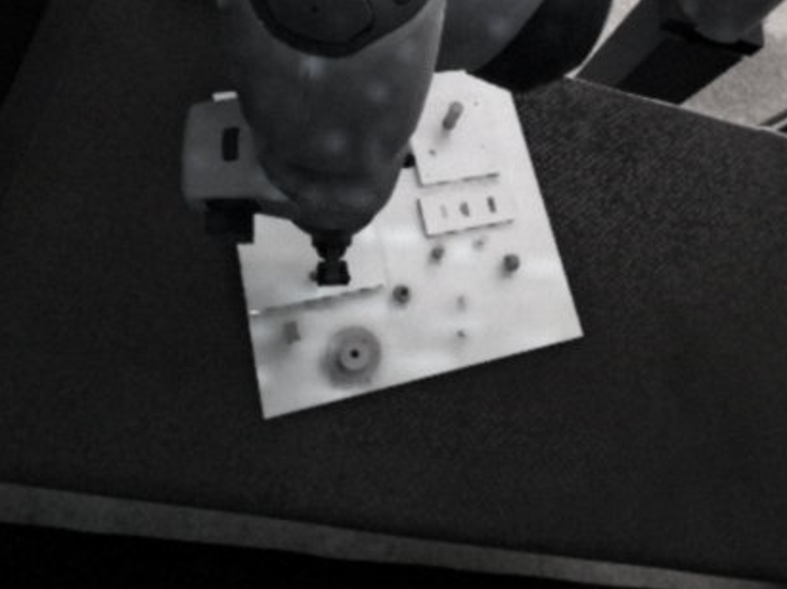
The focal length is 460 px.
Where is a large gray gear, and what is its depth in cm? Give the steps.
Pixel: (349, 335)
Endpoints: (336, 376), (371, 332)
Span in pixels = √((371 − 336)² + (376 − 332)²) = 56 px
Real span ≈ 5.9 cm
Distance from the camera = focal length × real span ÷ span in pixels = 460 × 5.9 ÷ 56 = 48.5 cm
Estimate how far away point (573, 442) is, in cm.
54.4
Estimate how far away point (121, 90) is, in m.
0.54
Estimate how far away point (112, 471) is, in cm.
44.6
